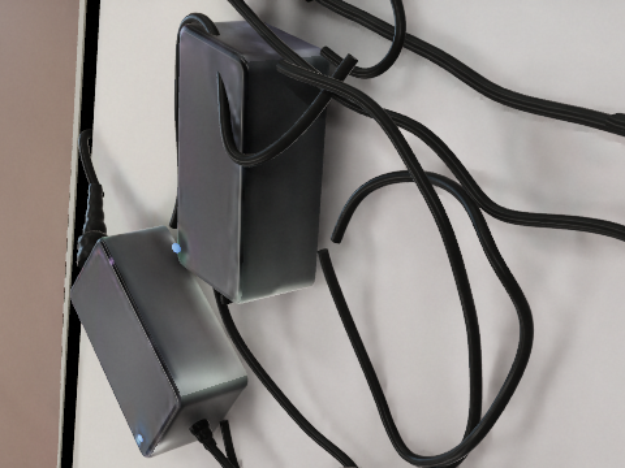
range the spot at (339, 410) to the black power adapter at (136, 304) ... 92 millimeters.
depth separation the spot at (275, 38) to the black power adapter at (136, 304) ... 77 millimeters.
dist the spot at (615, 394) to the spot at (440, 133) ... 88 millimeters.
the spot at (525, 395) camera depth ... 287 millimeters.
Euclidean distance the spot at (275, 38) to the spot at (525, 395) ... 131 millimeters.
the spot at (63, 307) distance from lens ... 498 millimeters.
